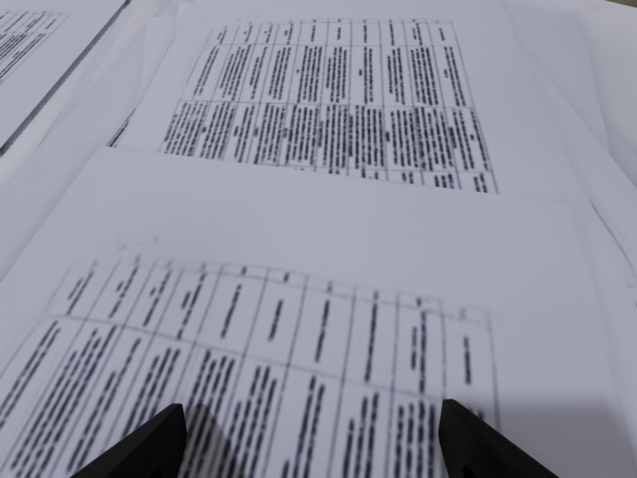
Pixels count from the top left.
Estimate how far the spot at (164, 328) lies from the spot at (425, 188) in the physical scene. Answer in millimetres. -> 115 millimetres
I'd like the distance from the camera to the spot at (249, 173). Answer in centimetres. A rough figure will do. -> 14 centimetres
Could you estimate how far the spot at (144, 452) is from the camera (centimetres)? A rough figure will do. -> 7 centimetres
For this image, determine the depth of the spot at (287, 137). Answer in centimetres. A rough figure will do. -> 15 centimetres
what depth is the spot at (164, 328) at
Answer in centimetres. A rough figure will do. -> 11 centimetres
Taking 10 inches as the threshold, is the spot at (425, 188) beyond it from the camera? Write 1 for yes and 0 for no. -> 0
